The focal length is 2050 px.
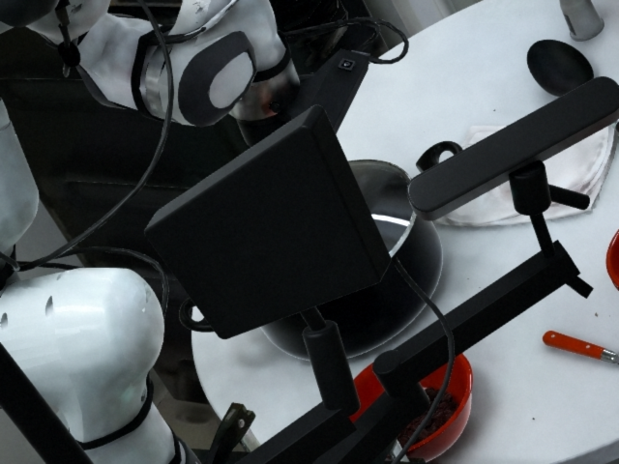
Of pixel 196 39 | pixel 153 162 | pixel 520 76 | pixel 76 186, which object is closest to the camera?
pixel 153 162

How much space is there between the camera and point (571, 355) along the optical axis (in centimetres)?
222.2

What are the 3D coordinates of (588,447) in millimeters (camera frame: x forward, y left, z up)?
(2108, -287, -221)

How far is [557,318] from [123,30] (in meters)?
0.574

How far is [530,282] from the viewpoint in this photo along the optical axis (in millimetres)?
1550

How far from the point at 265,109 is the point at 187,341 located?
1.219 meters

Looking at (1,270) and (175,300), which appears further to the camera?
(175,300)

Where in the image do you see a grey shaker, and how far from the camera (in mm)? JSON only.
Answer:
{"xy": [589, 25], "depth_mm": 2634}

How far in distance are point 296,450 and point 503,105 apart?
4.003ft

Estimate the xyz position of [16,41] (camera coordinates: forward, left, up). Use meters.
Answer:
(3.000, 0.428, 0.279)

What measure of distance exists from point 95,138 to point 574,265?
63.95 inches

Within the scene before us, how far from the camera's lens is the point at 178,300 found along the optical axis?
3.322 metres

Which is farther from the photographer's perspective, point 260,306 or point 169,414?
point 169,414

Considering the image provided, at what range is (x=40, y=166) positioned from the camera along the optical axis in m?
3.226

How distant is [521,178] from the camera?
1.502 meters

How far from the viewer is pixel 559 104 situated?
4.935 ft

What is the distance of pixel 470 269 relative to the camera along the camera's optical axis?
94.83 inches

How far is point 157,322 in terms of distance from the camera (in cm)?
178.5
